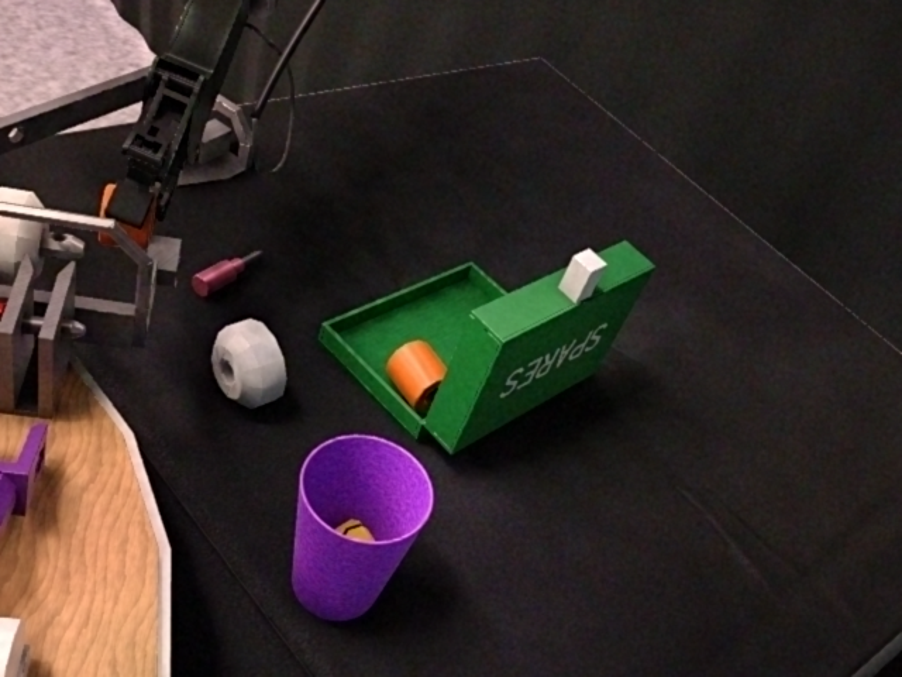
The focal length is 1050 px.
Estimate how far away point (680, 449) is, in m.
0.687
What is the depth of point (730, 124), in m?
1.202
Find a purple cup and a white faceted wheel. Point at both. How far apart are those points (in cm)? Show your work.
Purple cup: at (389, 494), depth ≈ 52.8 cm
White faceted wheel: at (243, 358), depth ≈ 58.4 cm
Difference in the image plane ≈ 10.8 cm
Depth difference = 58.4 - 52.8 = 5.6 cm
Straight-line distance = sqrt(difference in the image plane^2 + depth difference^2) = sqrt(10.8^2 + 5.6^2) = 12.2 cm
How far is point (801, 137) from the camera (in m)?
1.132
